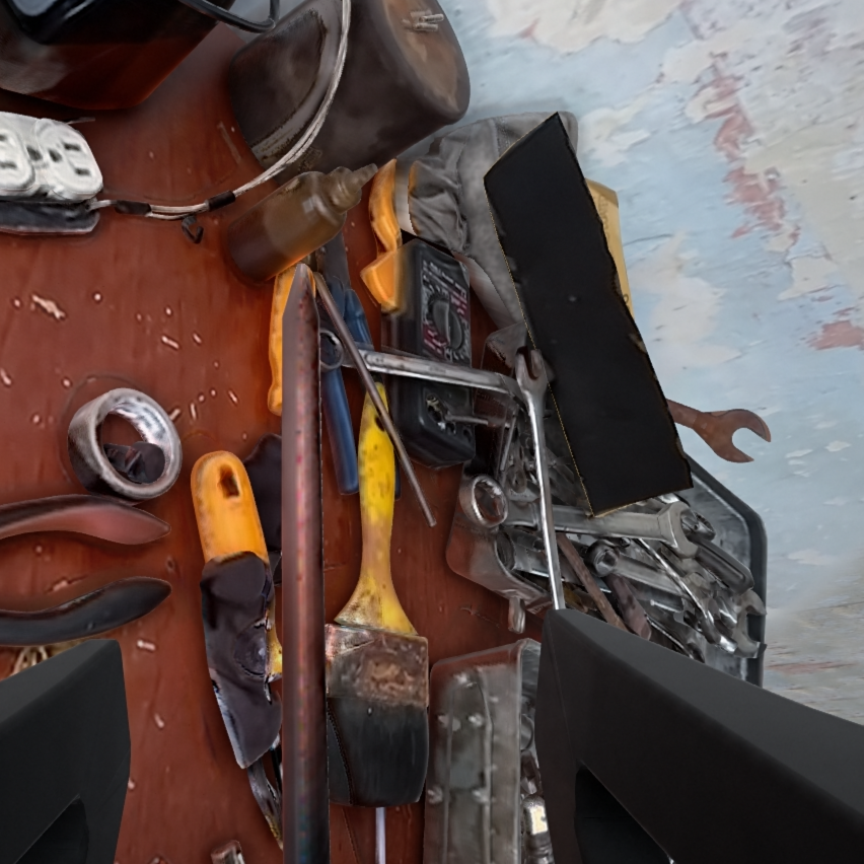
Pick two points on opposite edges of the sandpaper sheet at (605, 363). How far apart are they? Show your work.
True size ~ 21.1 cm
Edges: (529, 131), (650, 497)
Size in the image = sqrt((650 - 529)**2 + (497 - 131)**2) = 385 px
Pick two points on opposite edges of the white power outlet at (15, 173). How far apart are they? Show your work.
True size ~ 4.8 cm
Edges: (11, 233), (19, 114)
Size in the image = sqrt((19 - 11)**2 + (233 - 114)**2) = 119 px
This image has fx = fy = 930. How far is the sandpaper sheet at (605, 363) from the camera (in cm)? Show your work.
Distance from the camera = focal length * true size / size in the image = 930 * 21.1 / 385 = 51.0 cm
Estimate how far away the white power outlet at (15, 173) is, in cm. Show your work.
Distance from the camera = focal length * true size / size in the image = 930 * 4.8 / 119 = 37.5 cm
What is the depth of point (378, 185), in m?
0.596
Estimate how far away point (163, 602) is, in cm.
37.7
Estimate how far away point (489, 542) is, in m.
0.510
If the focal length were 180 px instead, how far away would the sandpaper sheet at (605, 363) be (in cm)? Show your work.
Distance from the camera = focal length * true size / size in the image = 180 * 21.1 / 385 = 9.9 cm
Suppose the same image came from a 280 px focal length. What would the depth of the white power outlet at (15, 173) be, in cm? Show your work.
Distance from the camera = focal length * true size / size in the image = 280 * 4.8 / 119 = 11.3 cm
